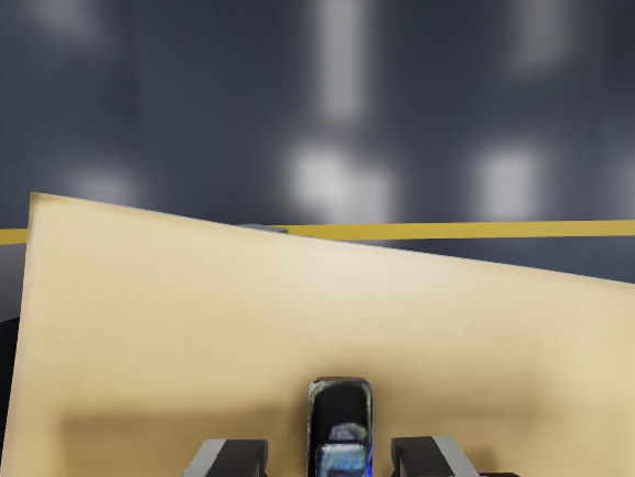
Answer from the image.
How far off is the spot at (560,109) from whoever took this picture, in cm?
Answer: around 120.9 centimeters
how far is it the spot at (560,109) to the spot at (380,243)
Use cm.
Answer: around 88.0 centimeters
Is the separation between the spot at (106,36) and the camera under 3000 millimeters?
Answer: yes
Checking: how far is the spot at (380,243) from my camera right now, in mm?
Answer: around 1274 millimeters
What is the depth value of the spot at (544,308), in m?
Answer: around 0.112 meters
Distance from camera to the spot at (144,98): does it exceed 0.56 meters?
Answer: yes
